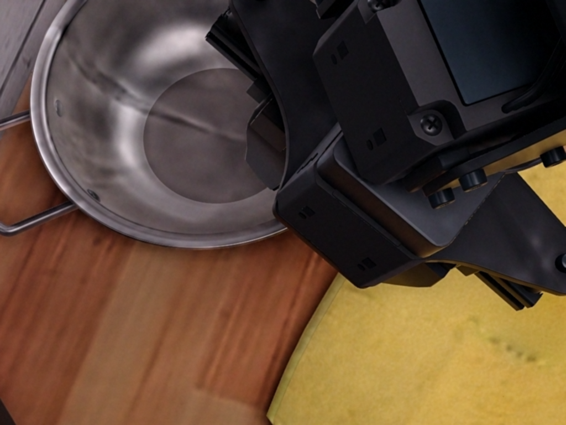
further back: point (485, 21) or point (529, 161): Point (529, 161)
spatial distance point (529, 161) to point (539, 314): 4.7 inches
point (237, 102) z-depth: 16.3 inches
point (539, 314) z distance from camera: 14.9 inches
camera-to-point (90, 43) distance: 15.9 inches
